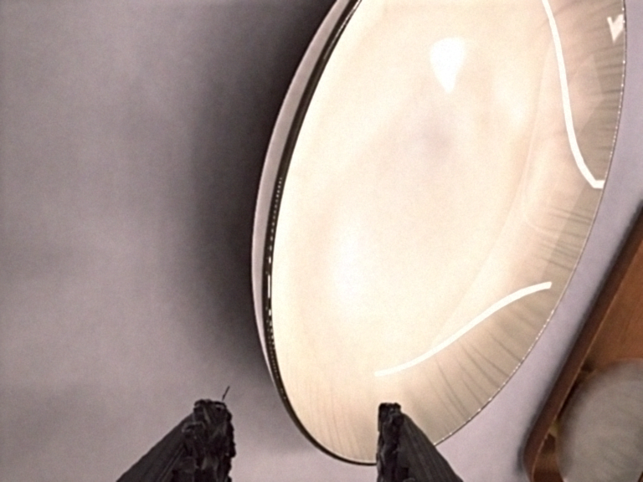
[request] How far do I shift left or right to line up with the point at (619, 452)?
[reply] right 0.174m
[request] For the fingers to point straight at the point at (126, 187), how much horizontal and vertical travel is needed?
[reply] left 0.040m, then up 0.027m
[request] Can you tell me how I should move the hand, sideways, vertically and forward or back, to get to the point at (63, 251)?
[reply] left 0.051m, then up 0.017m, then forward 0.033m
